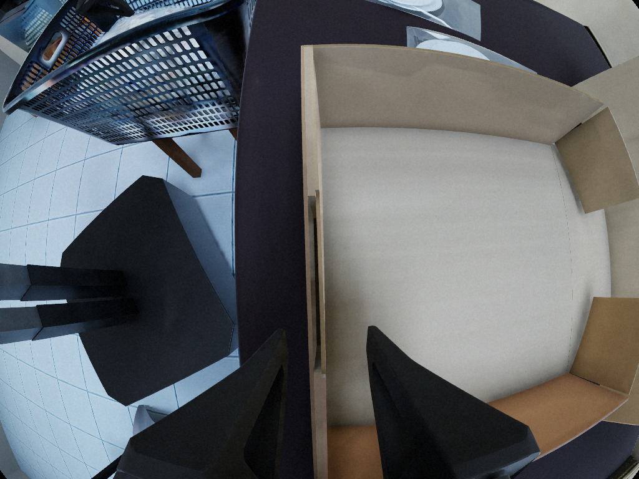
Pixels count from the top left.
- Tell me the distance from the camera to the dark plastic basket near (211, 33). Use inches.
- 9.9 inches
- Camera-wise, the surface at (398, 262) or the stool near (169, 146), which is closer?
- The surface at (398, 262)
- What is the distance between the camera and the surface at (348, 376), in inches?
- 5.9 inches
